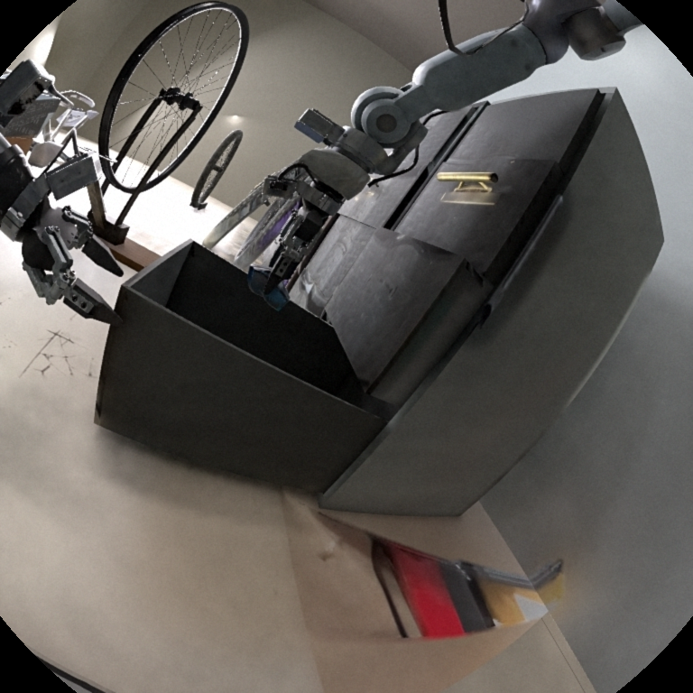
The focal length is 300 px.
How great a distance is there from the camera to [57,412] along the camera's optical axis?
244 mm

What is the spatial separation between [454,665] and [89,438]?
0.563 m

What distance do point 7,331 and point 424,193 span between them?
29.15 inches

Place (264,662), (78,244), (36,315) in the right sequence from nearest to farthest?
(264,662)
(78,244)
(36,315)

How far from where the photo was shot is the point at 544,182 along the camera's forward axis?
26.4 centimetres

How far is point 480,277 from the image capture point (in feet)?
0.998

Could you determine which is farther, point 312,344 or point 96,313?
point 312,344

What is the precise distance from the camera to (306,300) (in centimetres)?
73.7

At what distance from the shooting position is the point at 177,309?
19.28 inches

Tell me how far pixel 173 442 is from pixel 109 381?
10.5cm

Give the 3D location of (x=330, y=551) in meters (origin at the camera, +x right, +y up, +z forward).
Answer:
(-0.021, -0.279, 0.346)

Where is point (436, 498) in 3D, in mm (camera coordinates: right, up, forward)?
(166, -282, 495)

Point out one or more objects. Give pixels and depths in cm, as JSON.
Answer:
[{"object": "mountain bike wheel", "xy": [240, 212], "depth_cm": 87.7}, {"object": "wheel truing stand", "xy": [135, 253], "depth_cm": 67.1}, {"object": "bicycle wheel", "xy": [102, 148], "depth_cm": 41.0}]

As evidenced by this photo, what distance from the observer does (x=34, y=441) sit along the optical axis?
19.4 centimetres

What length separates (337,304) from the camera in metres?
0.518

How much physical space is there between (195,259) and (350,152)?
31.0 centimetres

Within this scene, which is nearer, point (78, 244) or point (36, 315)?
point (78, 244)

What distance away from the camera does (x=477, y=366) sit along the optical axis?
0.347 meters
